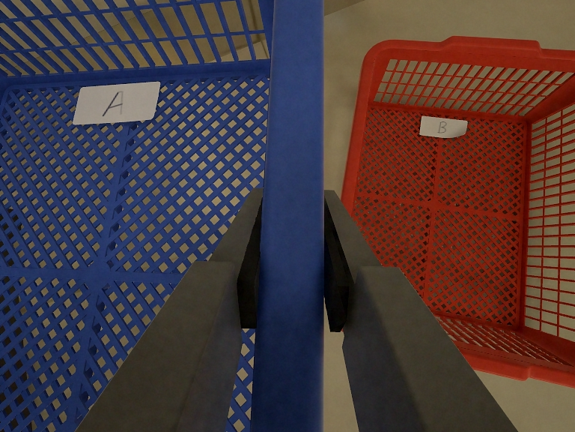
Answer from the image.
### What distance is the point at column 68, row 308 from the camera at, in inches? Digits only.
5.5

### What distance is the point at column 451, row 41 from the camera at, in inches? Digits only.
10.1

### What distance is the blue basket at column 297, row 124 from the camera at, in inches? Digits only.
2.0

